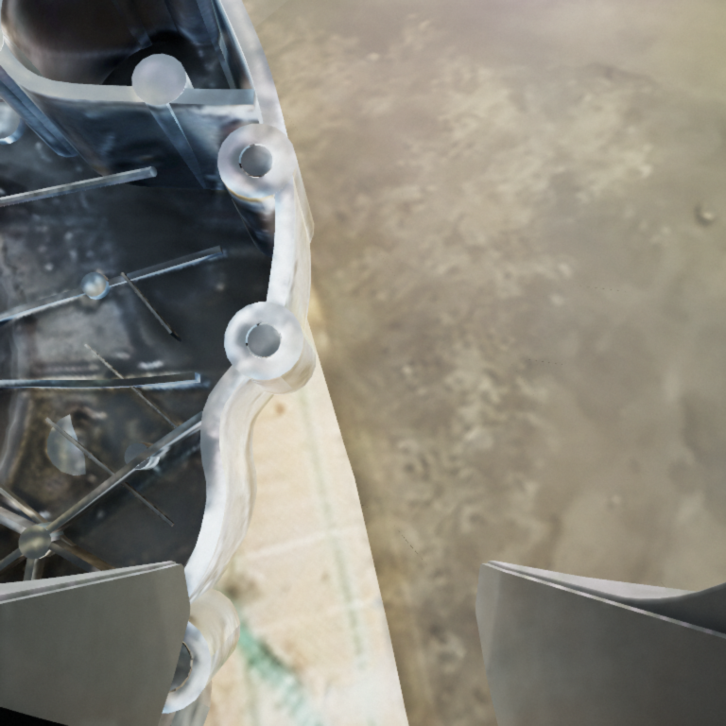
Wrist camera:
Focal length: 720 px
**What direction, left or right, puts the gripper in line with the point at [308, 633]?**
Left

**I'm aiming for the point at [76, 442]: left or right from here?**
Left

**How much should the claw move across and up or down to aim at the point at [105, 166]?**
Left by 87 mm and up by 28 mm

**Report the depth value at the point at [76, 442].**
About 255 mm

**In the picture from the camera on the wrist, what's the up/down difference between the point at [308, 633] and the gripper's direction line?**
Down by 122 mm

